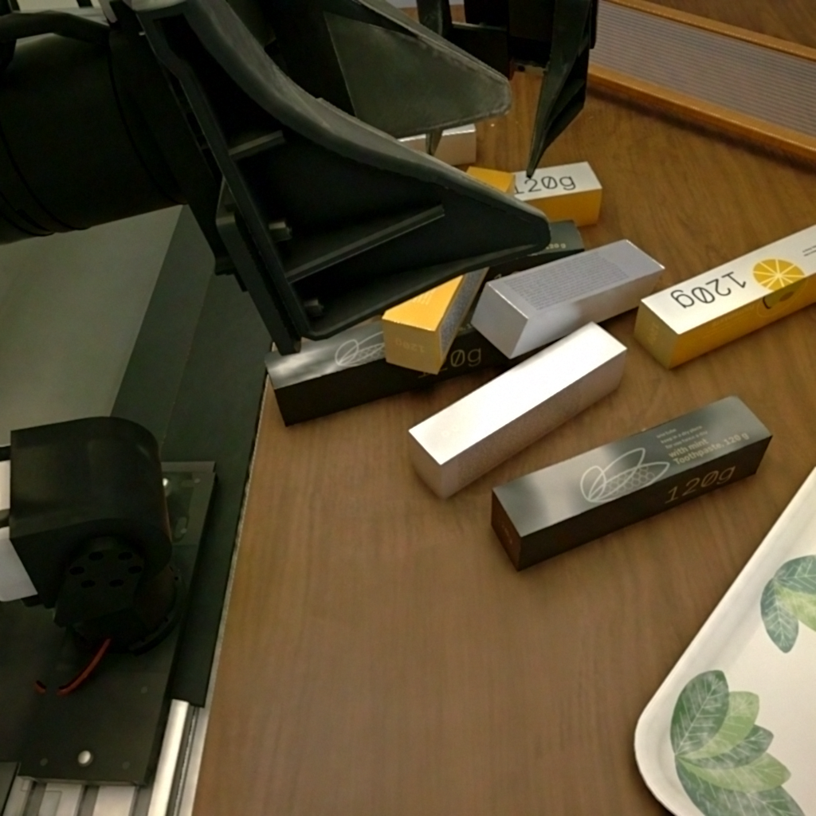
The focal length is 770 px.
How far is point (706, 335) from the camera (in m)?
0.578
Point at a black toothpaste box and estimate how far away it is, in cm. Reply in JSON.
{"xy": [541, 517], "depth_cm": 46.3}
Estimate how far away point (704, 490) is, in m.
0.512
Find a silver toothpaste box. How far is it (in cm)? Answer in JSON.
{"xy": [556, 290], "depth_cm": 54.8}
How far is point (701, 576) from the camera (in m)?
0.480
